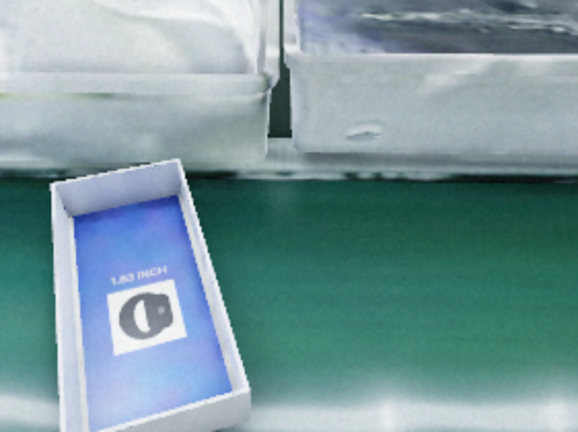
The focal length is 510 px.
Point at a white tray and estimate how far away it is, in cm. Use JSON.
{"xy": [151, 180], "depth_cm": 28.8}
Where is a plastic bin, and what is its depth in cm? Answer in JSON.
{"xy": [3, 130], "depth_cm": 30.4}
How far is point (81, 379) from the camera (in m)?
0.22
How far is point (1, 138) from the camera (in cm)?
30.9
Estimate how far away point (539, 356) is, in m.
0.23
